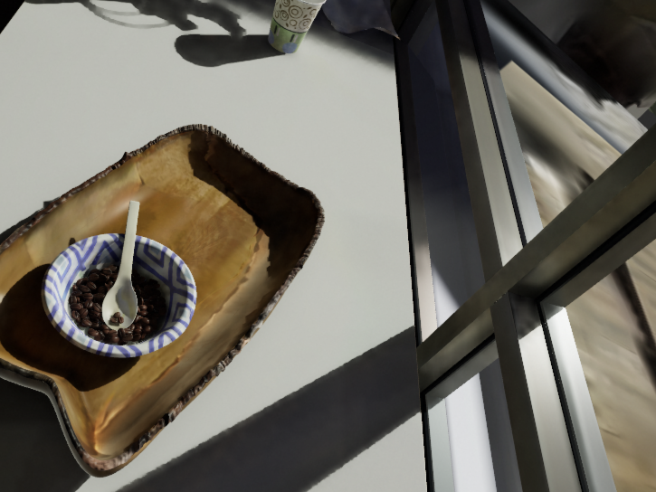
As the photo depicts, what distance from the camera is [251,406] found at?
634 mm

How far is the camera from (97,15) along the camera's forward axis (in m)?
0.931

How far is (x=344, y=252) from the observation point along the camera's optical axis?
82.7cm

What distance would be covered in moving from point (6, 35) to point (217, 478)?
27.14 inches

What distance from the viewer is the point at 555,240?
759 millimetres

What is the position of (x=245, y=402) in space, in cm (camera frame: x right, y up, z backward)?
(-9.1, -17.3, -63.3)

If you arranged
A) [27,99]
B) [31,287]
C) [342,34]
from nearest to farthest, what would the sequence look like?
[31,287] < [27,99] < [342,34]

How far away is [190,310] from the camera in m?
0.614

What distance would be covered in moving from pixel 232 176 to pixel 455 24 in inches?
30.36

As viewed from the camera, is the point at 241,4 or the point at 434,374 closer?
the point at 434,374

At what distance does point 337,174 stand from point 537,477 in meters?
0.515

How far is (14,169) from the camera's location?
69.8 centimetres

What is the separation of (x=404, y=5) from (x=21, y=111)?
1341mm

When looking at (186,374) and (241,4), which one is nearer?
(186,374)

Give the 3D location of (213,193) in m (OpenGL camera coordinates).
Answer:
(-0.154, 0.071, -0.775)

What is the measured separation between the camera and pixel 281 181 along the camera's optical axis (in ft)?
2.581

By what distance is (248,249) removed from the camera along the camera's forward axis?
739 mm
